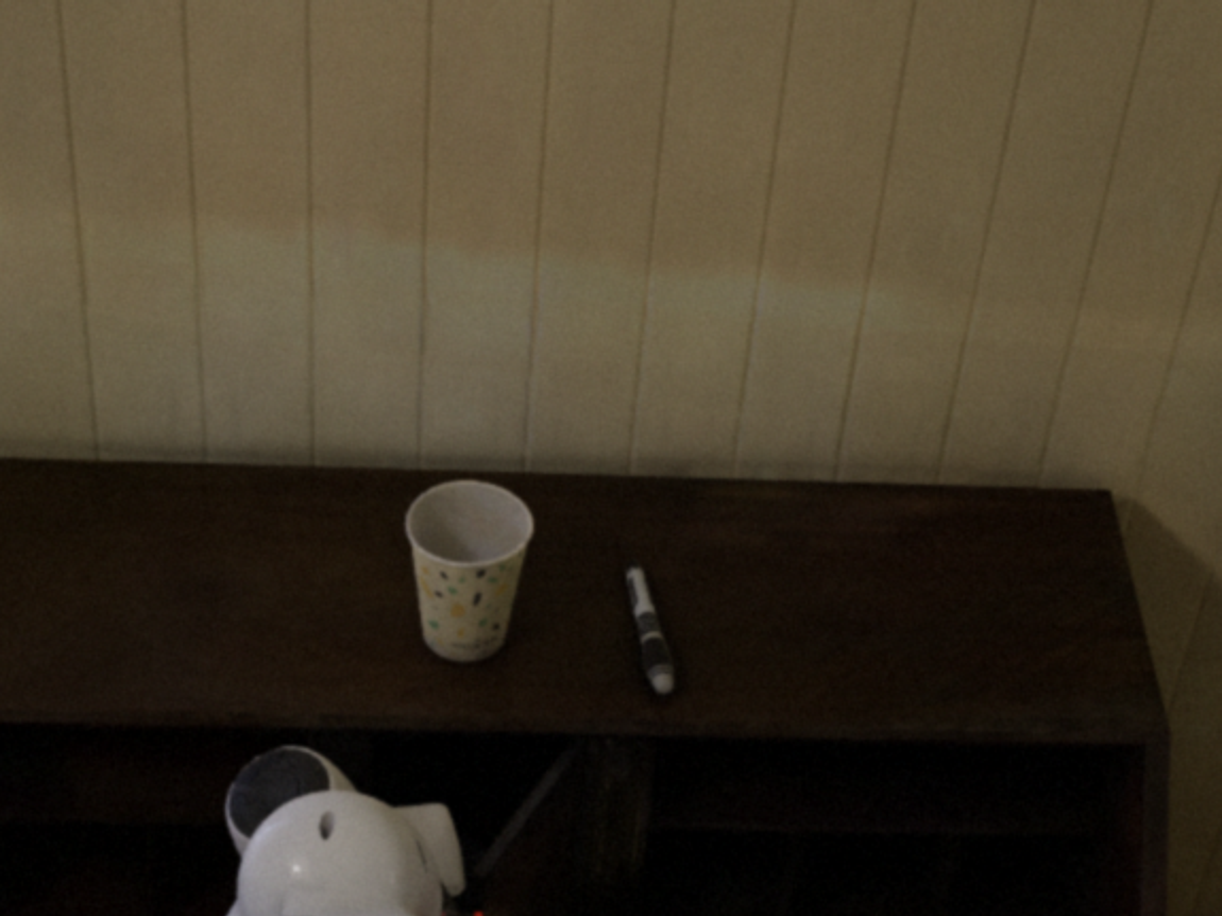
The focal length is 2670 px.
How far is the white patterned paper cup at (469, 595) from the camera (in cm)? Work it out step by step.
Actual size: about 13.2 cm
Opposite edges: (469, 480), (469, 660)
Size in the image = 660 - 480 = 180 px
Distance from the camera = focal length * actual size / size in the image = 2670 * 13.2 / 180 = 195.8 cm
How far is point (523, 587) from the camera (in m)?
2.00
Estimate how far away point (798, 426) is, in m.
2.12
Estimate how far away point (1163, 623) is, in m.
2.30
